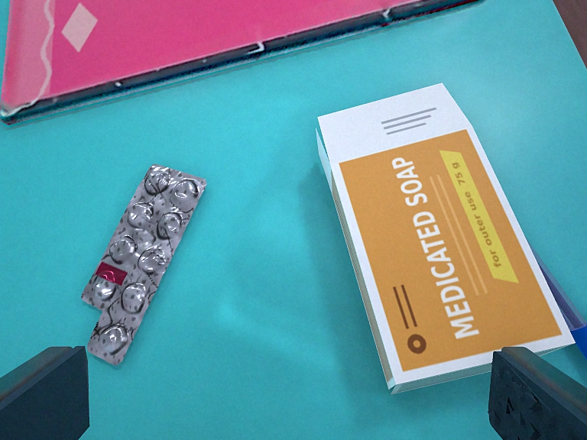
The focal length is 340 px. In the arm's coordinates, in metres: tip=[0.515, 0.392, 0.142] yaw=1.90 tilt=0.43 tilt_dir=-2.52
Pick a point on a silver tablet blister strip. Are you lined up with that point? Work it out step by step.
Silver tablet blister strip: pixel (132, 259)
Where the gripper would land: (311, 361)
Offset right in the picture ≈ -0.088 m
Offset up in the picture ≈ 0.047 m
Picture right, in the arm's axes = (cos(yaw), sin(yaw)) = (cos(1.90), sin(1.90)) = (-0.323, 0.946)
Picture up, in the arm's axes = (-sin(yaw), cos(yaw)) = (-0.946, -0.323)
Move = offset right * picture right + offset up * picture up = -0.088 * (-0.323, 0.946) + 0.047 * (-0.946, -0.323) = (-0.016, -0.098) m
New position = tip + move = (0.515, 0.392) + (-0.016, -0.098) = (0.499, 0.294) m
Length of the move = sqrt((-0.016)^2 + (-0.098)^2) = 0.099 m
Lined up (within 0.02 m)? 0.099 >= 0.02, so no
